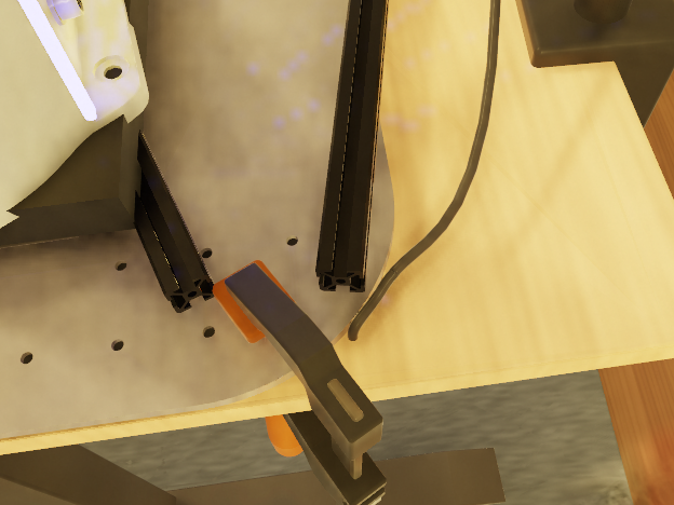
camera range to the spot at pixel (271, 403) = 272 millimetres
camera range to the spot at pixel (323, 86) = 349 millimetres
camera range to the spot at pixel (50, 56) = 263 millimetres
